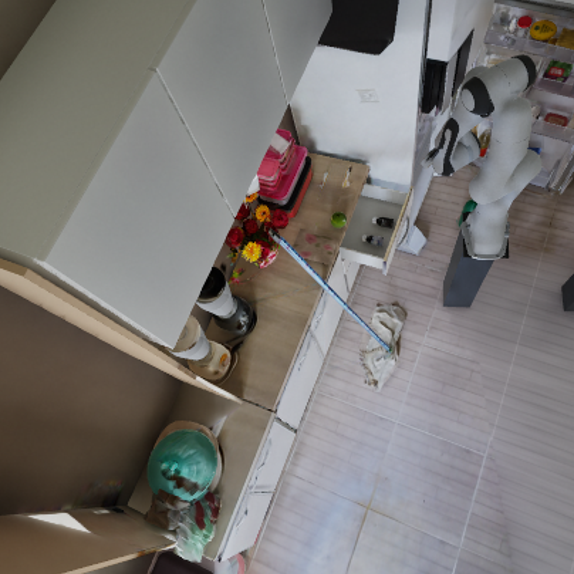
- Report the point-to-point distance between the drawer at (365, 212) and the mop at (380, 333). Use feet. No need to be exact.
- Around 2 feet, point to point.
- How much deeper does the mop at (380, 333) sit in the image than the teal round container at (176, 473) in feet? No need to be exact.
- Close to 3 feet.
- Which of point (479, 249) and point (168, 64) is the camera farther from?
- Point (479, 249) is further away.
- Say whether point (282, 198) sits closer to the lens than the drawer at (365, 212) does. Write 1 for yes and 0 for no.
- 1
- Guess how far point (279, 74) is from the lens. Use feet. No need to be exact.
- Looks like 4 feet.
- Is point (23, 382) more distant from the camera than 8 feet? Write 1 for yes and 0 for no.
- 0
